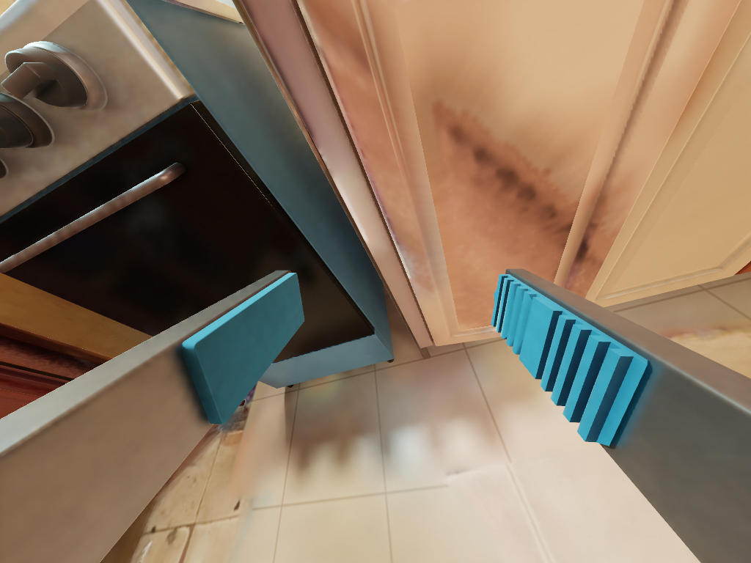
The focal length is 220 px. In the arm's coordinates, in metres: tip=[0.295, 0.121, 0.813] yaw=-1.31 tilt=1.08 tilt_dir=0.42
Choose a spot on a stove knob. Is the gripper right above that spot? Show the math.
Stove knob: pixel (54, 91)
Where the gripper would land: (475, 452)
Gap right in the picture: about -0.291 m
Gap up in the picture: about 0.205 m
Picture right, in the arm's axes = (cos(yaw), sin(yaw)) = (cos(-1.31), sin(-1.31)) = (0.258, -0.966)
Picture up, in the arm's axes = (-sin(yaw), cos(yaw)) = (0.966, 0.258)
Move = gap right * picture right + gap up * picture up = -0.291 * (0.258, -0.966) + 0.205 * (0.966, 0.258) = (0.123, 0.334) m
New position = tip + move = (0.295, 0.121) + (0.123, 0.334) = (0.418, 0.455) m
Length of the move = sqrt(0.123^2 + 0.334^2) = 0.356 m
Lined up (within 0.02 m)? 0.356 >= 0.02, so no
